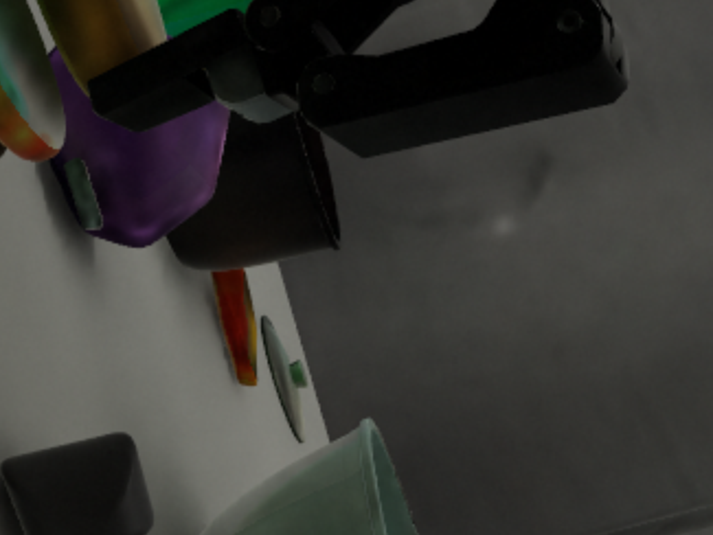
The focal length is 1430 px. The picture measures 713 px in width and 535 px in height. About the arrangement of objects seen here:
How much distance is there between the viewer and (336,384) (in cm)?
130.4

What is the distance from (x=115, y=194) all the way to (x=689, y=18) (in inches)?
37.01

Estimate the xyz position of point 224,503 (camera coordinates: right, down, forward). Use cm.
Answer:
(-5.9, 10.6, 63.5)

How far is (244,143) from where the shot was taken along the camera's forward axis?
0.678 metres

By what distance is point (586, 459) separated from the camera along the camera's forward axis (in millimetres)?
1267

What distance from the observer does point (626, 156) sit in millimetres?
1302

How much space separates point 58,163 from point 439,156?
837 mm

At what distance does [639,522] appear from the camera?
4.095 ft

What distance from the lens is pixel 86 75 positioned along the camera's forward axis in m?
0.301

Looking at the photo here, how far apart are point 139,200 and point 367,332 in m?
0.810

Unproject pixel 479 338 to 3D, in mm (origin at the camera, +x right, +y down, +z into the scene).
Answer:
(110, 65, 1303)

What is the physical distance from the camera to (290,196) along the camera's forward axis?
2.244 feet

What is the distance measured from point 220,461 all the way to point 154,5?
0.357m

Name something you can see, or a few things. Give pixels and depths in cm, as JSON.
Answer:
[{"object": "pale green lid", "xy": [286, 391], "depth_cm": 93.9}, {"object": "dark grey toy", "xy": [64, 505], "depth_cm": 34.1}, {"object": "long red-orange wedge", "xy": [242, 338], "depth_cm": 76.8}]

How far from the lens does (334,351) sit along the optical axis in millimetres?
1305
